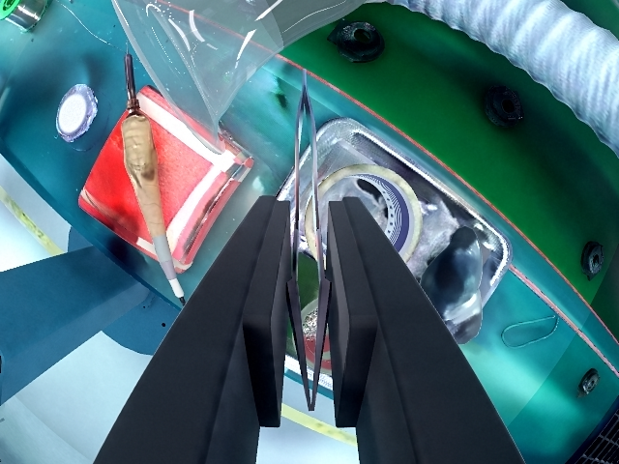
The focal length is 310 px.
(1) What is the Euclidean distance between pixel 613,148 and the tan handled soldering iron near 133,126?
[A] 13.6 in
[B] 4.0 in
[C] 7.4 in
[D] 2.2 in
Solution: A
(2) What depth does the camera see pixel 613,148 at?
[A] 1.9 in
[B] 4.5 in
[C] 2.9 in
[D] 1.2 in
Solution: B
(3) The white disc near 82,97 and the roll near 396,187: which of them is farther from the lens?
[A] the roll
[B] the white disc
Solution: B
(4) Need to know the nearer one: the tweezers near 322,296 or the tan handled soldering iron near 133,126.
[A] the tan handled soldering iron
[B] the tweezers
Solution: B
